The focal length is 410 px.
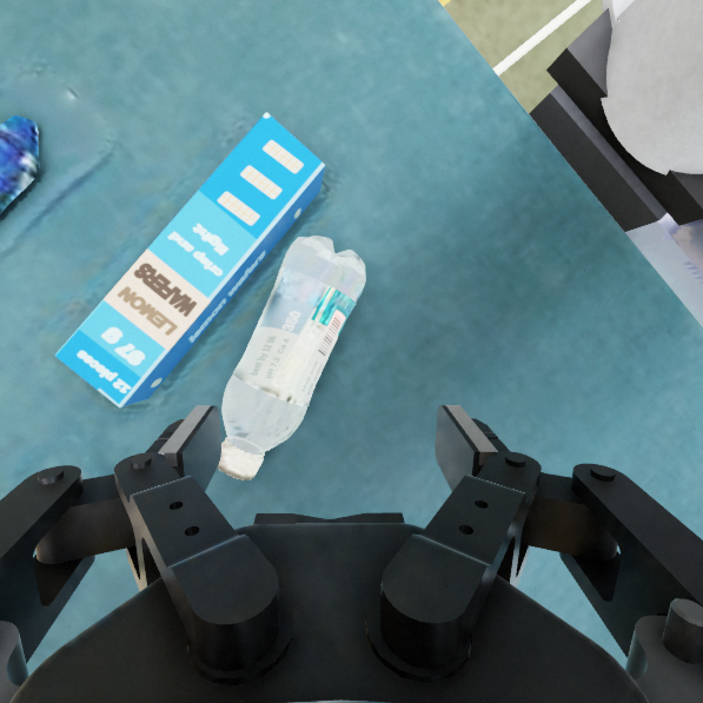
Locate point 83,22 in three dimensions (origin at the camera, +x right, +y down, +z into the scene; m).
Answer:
(-0.198, -0.242, 0.296)

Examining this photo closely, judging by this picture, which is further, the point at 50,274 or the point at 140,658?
the point at 50,274

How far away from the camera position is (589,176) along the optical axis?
1.237 ft

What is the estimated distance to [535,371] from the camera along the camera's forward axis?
346 millimetres

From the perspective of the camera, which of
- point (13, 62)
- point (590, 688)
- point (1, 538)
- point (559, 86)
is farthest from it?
point (559, 86)

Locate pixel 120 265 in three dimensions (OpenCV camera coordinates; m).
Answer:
(-0.174, -0.064, 0.303)

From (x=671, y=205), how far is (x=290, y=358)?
1.105ft

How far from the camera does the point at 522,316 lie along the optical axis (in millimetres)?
343

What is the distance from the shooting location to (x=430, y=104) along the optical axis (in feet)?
1.082

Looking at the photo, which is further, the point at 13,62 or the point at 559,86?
the point at 559,86

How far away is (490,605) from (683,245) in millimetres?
614

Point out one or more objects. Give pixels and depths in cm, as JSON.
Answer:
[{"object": "clear water bottle", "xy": [250, 418], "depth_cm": 26.2}, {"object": "blue wafer box", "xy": [252, 196], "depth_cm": 26.7}]

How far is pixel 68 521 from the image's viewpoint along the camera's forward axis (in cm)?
9.2

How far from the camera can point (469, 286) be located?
337 millimetres

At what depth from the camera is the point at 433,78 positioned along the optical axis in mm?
330

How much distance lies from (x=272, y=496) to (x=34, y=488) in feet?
0.807

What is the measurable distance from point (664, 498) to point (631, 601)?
14.14 inches

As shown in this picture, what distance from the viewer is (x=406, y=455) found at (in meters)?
0.334
